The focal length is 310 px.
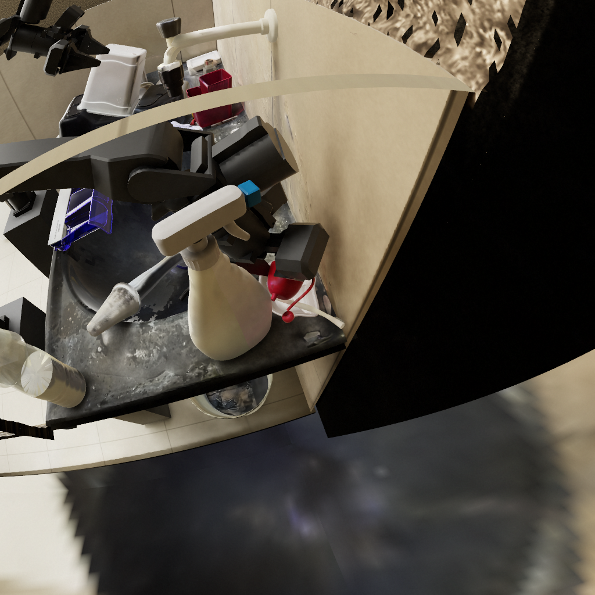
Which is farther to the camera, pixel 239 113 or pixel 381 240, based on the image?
pixel 239 113

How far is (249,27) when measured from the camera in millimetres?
290

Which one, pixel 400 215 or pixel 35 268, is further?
pixel 35 268

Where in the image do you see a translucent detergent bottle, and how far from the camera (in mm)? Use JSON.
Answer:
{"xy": [42, 368], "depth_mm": 288}

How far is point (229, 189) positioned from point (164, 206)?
0.10 meters

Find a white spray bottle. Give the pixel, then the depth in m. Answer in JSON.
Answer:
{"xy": [242, 307], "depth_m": 0.326}

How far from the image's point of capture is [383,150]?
197 millimetres

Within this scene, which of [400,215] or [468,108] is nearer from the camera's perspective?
[468,108]

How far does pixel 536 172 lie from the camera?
110 mm

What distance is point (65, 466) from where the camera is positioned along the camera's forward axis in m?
1.01

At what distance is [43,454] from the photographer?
1.01m

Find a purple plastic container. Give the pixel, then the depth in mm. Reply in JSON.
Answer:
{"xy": [84, 221], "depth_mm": 526}

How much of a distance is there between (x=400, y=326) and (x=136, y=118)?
0.29 metres

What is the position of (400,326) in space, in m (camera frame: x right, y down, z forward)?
(0.108, 0.031, 0.310)

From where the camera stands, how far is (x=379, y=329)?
36.8cm

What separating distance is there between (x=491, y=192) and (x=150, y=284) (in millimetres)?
521

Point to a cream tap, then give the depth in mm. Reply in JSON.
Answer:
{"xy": [171, 72], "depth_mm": 302}

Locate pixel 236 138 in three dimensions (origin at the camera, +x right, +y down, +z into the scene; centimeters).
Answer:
(-5.3, -13.8, 24.1)

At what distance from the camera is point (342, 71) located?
0.669ft

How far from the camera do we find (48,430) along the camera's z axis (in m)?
0.34

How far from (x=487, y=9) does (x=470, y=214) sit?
122 millimetres
